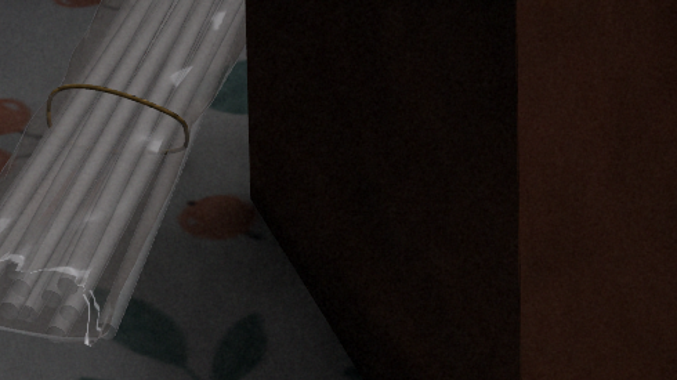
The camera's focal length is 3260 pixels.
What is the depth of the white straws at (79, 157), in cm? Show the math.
Actual size ~ 5.3 cm
Edge pixels: (26, 126), (166, 209)
Size in the image = sqrt((166 - 26)**2 + (209 - 126)**2) = 163 px
Depth = focal length * actual size / size in the image = 3260 * 5.3 / 163 = 106.0 cm
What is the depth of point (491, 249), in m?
0.796
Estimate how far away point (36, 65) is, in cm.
107.4
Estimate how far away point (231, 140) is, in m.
1.041
